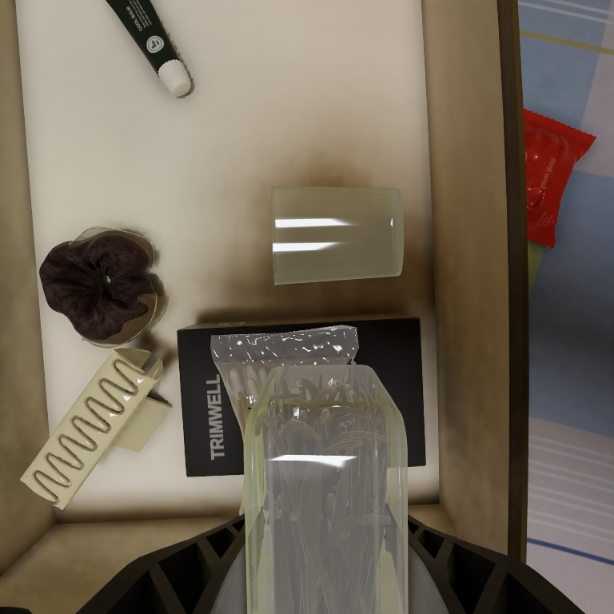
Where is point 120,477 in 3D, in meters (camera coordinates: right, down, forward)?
(-0.115, 0.105, 0.298)

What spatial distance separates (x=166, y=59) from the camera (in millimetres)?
269

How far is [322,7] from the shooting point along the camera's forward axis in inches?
11.13

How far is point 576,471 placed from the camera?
296 mm

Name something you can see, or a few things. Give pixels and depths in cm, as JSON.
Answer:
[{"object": "dark brown scrunchie", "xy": [121, 324], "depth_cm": 25.9}, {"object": "translucent plastic cup", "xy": [345, 231], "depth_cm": 25.9}, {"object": "dark green small tube", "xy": [146, 27], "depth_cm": 27.2}]

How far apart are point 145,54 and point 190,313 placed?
5.88 inches

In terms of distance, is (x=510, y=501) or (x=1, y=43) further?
(x=1, y=43)

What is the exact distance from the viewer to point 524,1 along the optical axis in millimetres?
283

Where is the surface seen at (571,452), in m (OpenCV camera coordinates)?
(0.161, 0.089, 0.295)

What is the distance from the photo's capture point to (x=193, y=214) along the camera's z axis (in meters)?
0.29

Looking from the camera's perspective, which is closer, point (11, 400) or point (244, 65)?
point (11, 400)

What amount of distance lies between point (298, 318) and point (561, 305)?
0.518ft

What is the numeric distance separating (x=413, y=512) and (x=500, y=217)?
7.29 inches

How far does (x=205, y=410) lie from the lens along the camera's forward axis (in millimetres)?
253

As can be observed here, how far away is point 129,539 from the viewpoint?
0.28 metres

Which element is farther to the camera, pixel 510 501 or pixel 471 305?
pixel 471 305

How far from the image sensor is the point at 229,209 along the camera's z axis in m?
0.29

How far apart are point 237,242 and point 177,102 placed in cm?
8.9
